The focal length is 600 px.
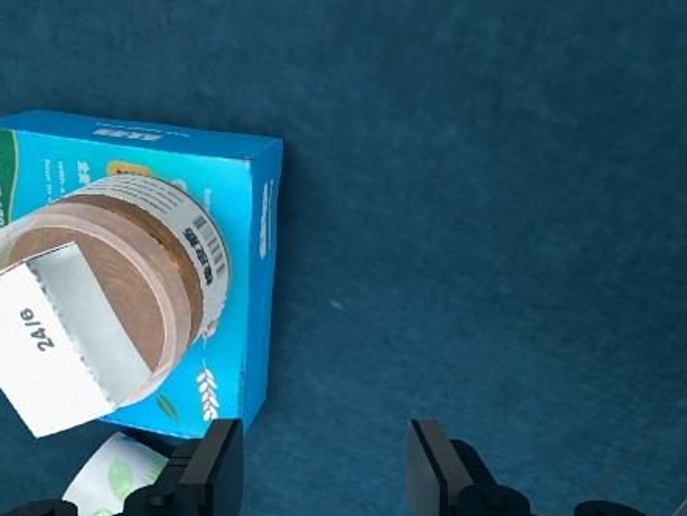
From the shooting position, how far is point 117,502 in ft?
1.131

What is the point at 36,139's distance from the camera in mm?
270

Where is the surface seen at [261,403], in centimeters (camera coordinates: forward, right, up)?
(35.5, -4.9, -8.6)

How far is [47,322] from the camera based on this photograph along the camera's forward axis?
0.191 metres

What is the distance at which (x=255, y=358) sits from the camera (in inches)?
12.44

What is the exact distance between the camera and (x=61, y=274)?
0.198 metres

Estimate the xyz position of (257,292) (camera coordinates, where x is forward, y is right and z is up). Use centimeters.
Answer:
(29.3, -4.3, -1.7)

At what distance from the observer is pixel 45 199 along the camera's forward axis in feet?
0.922

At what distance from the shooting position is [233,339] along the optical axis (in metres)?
0.290

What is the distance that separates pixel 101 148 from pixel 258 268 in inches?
3.54

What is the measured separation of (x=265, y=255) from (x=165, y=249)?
0.079 meters

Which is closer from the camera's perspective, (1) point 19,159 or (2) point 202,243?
(2) point 202,243

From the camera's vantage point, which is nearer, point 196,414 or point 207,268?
point 207,268

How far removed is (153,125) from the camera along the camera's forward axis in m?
0.302

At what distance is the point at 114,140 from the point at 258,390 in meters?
0.159

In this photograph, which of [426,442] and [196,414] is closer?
[426,442]
